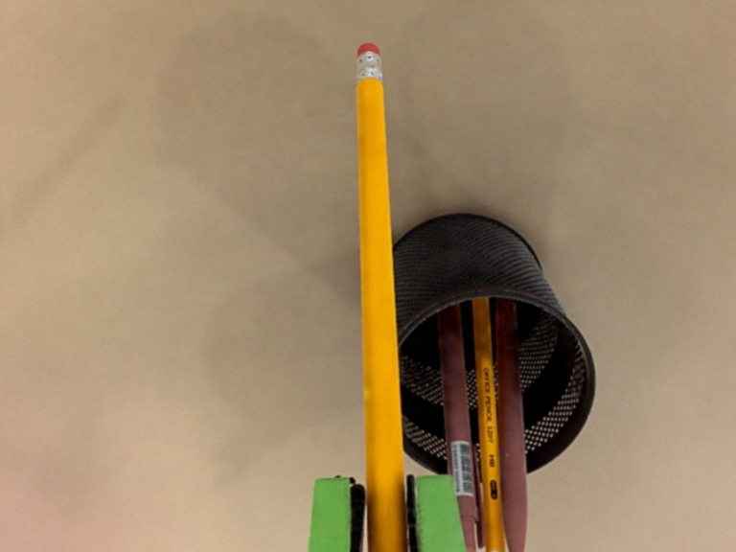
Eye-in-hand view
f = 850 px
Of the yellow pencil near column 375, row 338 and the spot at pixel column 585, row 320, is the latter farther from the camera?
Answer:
yes
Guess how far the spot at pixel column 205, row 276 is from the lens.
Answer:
0.409 m
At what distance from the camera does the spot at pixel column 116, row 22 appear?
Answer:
0.366 m
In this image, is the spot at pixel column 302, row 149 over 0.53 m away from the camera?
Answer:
no
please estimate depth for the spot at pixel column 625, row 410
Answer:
0.438 m
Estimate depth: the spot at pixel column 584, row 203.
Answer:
0.398 m
